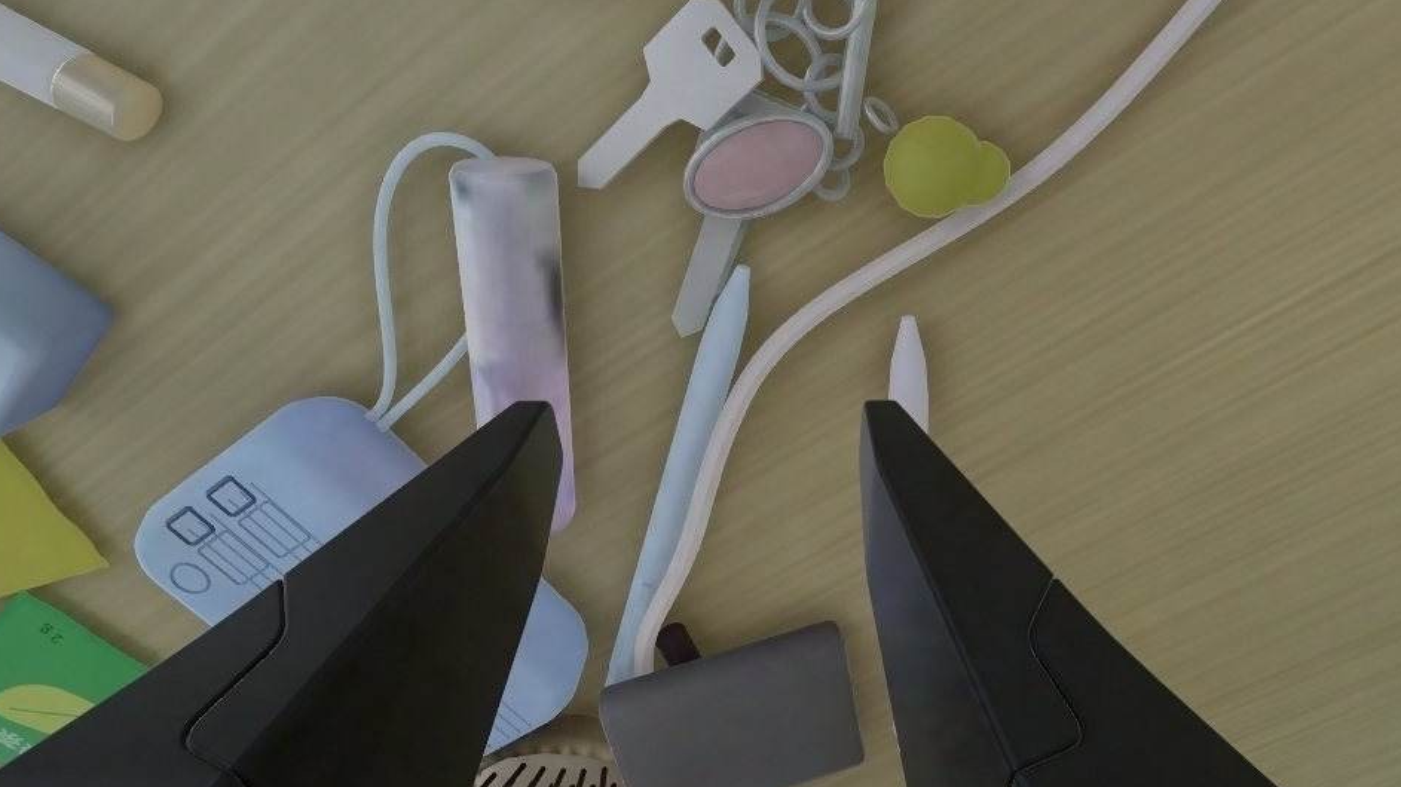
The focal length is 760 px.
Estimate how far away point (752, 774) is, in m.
0.229
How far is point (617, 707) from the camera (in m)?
0.211
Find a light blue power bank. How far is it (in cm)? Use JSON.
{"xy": [283, 510], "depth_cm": 18.1}
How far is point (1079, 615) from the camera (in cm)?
5.9
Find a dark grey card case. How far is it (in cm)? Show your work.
Pixel: (761, 746)
Edges: (616, 763), (853, 688)
Apparent span = √((853 − 616)² + (763 − 688)²) = 249 px
Physical span ≈ 7.1 cm
Distance from the camera = focal length × physical span / apparent span = 760 × 7.1 / 249 = 21.7 cm
